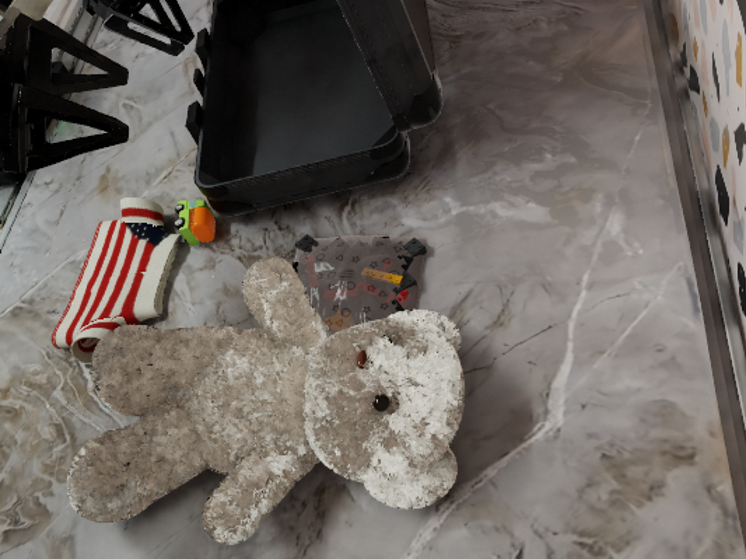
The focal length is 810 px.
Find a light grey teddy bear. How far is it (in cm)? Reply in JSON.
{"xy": [400, 385], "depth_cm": 58.9}
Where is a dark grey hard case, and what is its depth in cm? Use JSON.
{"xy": [374, 63], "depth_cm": 69.7}
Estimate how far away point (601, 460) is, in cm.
60.9
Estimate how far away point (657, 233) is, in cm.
72.0
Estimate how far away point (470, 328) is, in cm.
70.0
